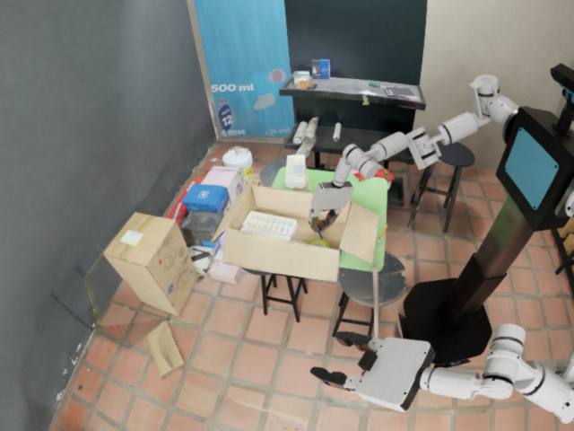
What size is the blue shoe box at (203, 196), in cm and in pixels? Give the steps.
Real size: about 34.8 cm
Edge pixels: (183, 196), (227, 198)
Size in the image = sqrt((227 - 183)^2 + (198 - 196)^2) = 44 px
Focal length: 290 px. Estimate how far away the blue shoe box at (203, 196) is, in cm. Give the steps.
Depth = focal length * real size / size in the image = 290 * 34.8 / 44 = 229.4 cm
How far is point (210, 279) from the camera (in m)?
2.069
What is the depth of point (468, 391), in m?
0.374
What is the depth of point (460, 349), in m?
1.270
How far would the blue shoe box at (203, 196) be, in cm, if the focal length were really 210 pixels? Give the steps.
Depth = focal length * real size / size in the image = 210 * 34.8 / 44 = 166.1 cm
